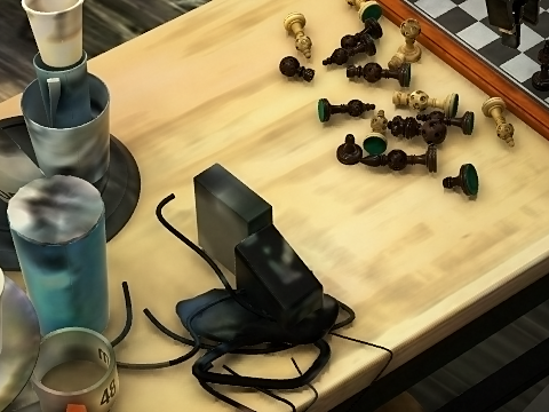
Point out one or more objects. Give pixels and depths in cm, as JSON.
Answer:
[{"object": "dark pawn", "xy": [366, 39], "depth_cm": 215.5}]

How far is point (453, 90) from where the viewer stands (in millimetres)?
2129

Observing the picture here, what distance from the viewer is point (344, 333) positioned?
1.864 metres

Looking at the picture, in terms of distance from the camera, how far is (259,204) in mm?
1846

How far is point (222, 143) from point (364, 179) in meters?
0.180

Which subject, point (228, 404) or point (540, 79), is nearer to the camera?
point (228, 404)

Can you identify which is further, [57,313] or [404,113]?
[404,113]

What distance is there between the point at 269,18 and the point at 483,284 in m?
0.517

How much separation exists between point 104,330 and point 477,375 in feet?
4.219

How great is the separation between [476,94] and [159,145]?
1.302 ft

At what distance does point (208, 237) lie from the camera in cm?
192.4

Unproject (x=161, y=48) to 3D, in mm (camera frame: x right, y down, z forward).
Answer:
(-143, -200, 2192)

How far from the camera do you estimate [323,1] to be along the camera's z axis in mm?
2252

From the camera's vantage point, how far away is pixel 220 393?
1.800 m

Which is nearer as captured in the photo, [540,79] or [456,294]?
[456,294]

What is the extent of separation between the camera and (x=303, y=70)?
213.7cm

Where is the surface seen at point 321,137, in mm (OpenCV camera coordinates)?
(57, -82, 2075)

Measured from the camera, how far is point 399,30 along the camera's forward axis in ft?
7.250
